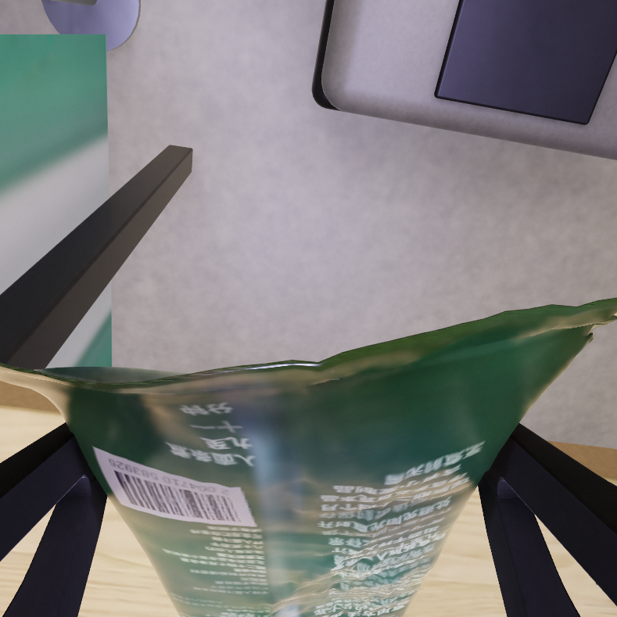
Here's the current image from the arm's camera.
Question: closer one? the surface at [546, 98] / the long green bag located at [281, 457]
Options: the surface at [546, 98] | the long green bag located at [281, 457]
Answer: the long green bag located at [281, 457]

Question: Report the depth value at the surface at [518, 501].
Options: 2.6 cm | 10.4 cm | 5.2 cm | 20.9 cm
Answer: 10.4 cm

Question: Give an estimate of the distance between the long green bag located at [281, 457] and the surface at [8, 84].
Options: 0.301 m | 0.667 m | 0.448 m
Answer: 0.448 m

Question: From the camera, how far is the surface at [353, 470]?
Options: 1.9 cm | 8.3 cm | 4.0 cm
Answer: 8.3 cm

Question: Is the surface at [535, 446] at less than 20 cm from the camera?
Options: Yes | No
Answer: Yes

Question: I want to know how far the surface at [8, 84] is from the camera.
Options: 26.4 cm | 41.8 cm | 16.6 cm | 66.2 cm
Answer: 41.8 cm

